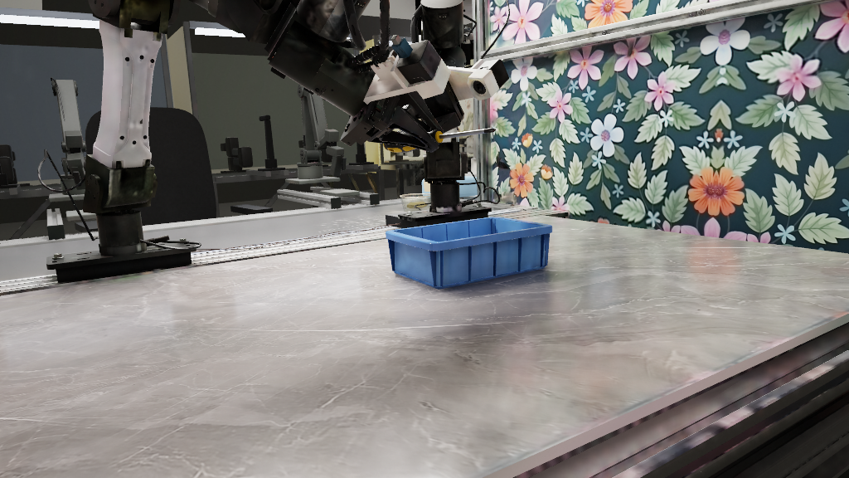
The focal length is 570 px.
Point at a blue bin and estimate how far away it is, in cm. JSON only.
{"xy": [516, 244], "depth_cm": 75.8}
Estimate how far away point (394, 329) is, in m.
0.562
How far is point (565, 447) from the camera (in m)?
0.352
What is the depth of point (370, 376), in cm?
45.3
